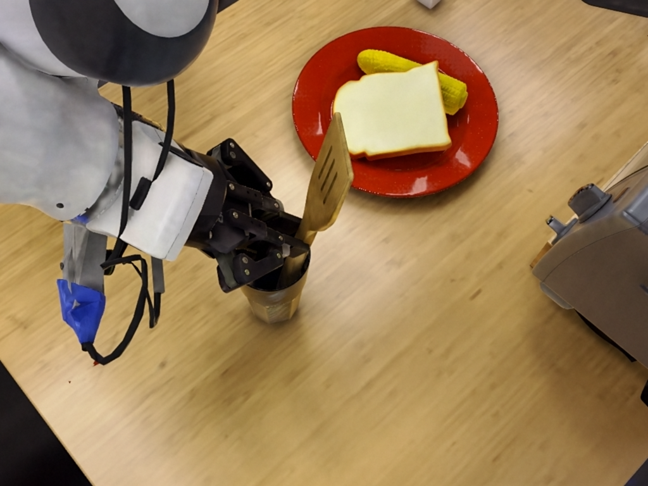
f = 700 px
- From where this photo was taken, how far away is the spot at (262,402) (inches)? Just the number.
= 28.8
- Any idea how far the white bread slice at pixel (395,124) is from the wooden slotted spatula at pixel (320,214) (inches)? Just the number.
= 12.1
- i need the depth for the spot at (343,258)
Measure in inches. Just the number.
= 31.6
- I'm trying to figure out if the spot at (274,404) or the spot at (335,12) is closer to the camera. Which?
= spot at (274,404)
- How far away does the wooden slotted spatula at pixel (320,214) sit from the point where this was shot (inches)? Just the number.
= 22.3
